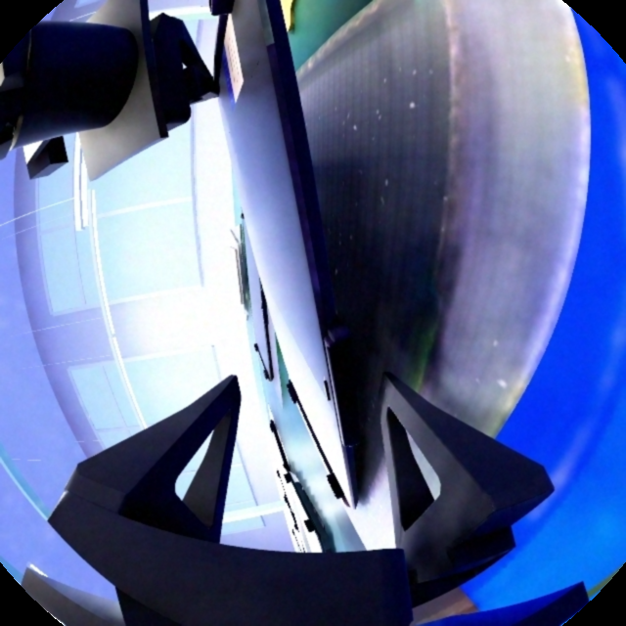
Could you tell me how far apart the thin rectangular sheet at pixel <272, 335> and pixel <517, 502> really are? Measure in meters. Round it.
approximately 0.47 m
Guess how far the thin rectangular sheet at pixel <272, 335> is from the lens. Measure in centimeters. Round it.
approximately 48 cm
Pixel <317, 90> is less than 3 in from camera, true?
no
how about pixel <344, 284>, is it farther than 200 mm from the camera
no
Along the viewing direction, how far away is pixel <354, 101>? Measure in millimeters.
approximately 118 mm
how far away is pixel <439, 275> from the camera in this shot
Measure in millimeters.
approximately 95 mm
